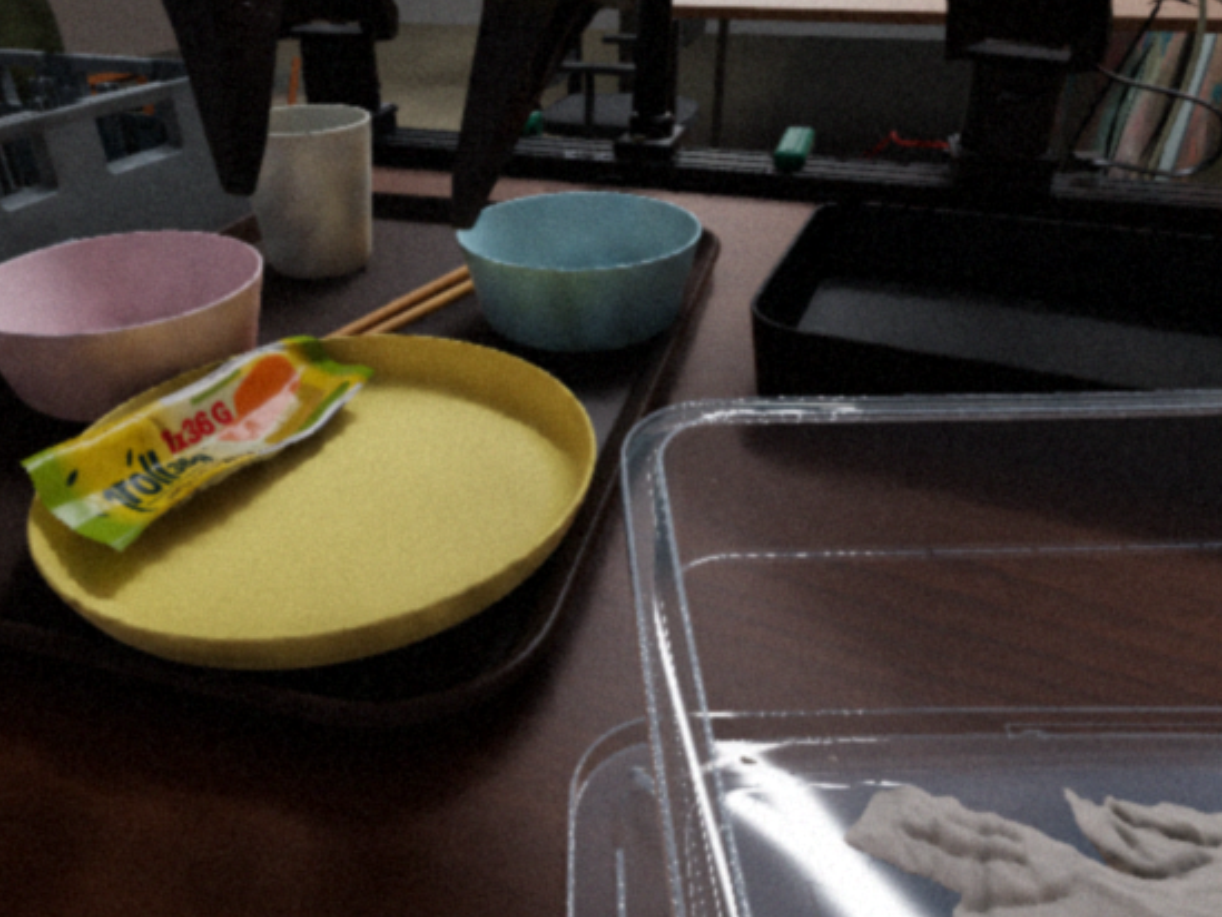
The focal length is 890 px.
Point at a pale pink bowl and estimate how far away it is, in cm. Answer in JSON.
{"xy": [92, 310], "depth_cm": 42.8}
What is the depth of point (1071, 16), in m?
0.521
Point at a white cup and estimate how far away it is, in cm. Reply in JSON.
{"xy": [332, 196], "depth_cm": 47.8}
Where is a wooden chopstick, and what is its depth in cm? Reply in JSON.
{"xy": [435, 308], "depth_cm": 46.0}
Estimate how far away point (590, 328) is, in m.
0.403
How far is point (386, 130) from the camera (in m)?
0.741
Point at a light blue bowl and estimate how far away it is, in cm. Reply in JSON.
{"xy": [584, 257], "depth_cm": 49.3}
